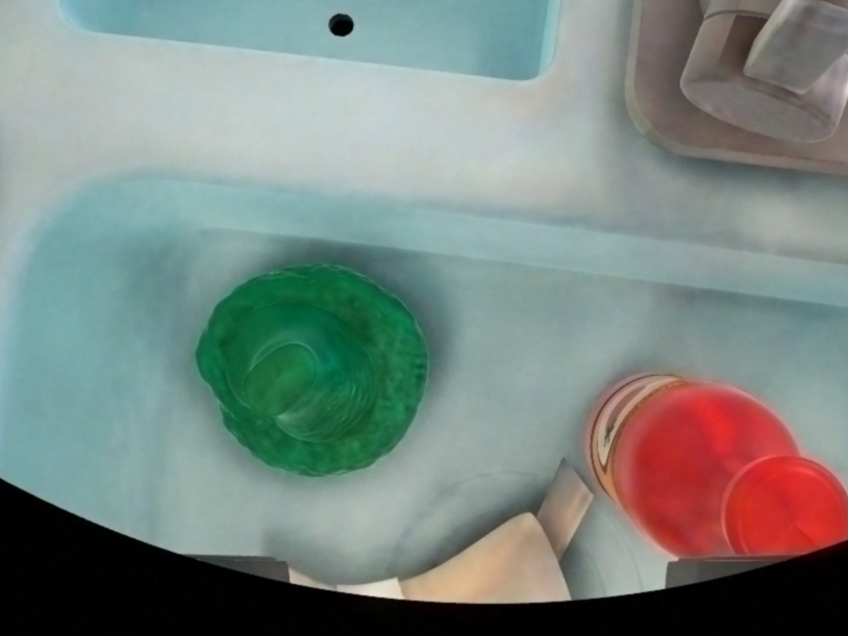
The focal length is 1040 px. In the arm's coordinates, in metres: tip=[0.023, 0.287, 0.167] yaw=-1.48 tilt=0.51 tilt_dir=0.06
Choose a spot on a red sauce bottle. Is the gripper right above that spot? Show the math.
Red sauce bottle: pixel (700, 481)
Going straight down, the gripper lands at: (476, 452)
Offset right in the picture ≈ 0.036 m
Offset up in the picture ≈ 0.006 m (as if seen from straight overhead; perspective puts the point's pixel below the landing spot)
Picture right, in the arm's axes = (cos(yaw), sin(yaw)) = (cos(-1.48), sin(-1.48)) = (0.091, -0.996)
Picture up, in the arm's axes = (-sin(yaw), cos(yaw)) = (0.996, 0.091)
Move = offset right × picture right + offset up × picture up = 0.036 × (0.091, -0.996) + 0.006 × (0.996, 0.091) = (0.009, -0.035) m
Goal = tip + move = (0.023, 0.287) + (0.009, -0.035) = (0.032, 0.252) m
Length of the move = √(0.009² + (-0.035)²) = 0.036 m
Lined up (within 0.02 m)? 0.036 ≥ 0.02, so no
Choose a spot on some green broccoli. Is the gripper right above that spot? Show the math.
Green broccoli: pixel (298, 354)
Going straight down, the gripper lands at: (476, 452)
Offset right in the picture ≈ -0.034 m
Offset up in the picture ≈ 0.024 m
Picture right, in the arm's axes = (cos(yaw), sin(yaw)) = (cos(-1.48), sin(-1.48)) = (0.091, -0.996)
Picture up, in the arm's axes = (-sin(yaw), cos(yaw)) = (0.996, 0.091)
Move = offset right × picture right + offset up × picture up = -0.034 × (0.091, -0.996) + 0.024 × (0.996, 0.091) = (0.021, 0.036) m
Goal = tip + move = (0.023, 0.287) + (0.021, 0.036) = (0.044, 0.323) m
Length of the move = √(0.021² + 0.036²) = 0.042 m
Lined up (within 0.02 m)? 0.042 ≥ 0.02, so no
